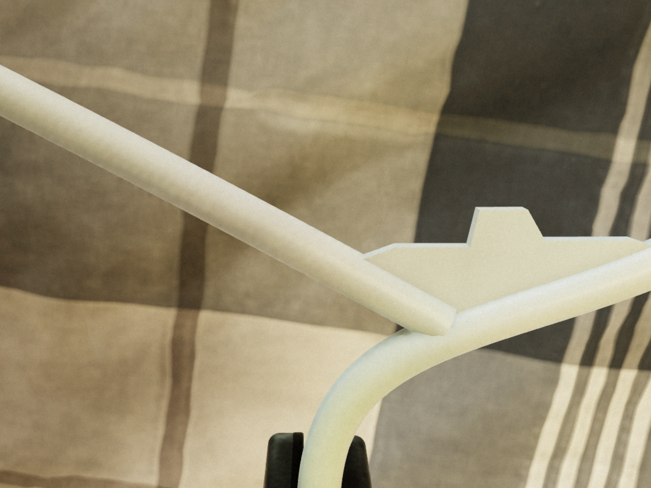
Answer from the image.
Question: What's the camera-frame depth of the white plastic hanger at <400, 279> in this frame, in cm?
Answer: 9.2cm

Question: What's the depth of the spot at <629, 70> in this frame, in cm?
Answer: 20.9cm

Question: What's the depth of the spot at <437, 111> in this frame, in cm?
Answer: 20.9cm

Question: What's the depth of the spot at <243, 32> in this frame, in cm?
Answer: 20.4cm

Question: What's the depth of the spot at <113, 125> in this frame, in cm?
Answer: 9.1cm

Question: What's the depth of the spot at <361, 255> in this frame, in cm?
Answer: 9.3cm

